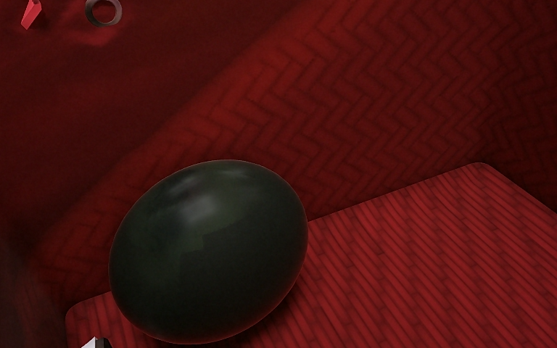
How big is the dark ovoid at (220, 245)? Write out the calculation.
Physical span ≈ 7.0 cm
Endpoints: (114, 299), (302, 205)
Span in pixels = sqrt((302 - 114)^2 + (299 - 205)^2) = 210 px
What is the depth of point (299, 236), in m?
0.161
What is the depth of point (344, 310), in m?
0.195
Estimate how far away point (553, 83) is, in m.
0.209
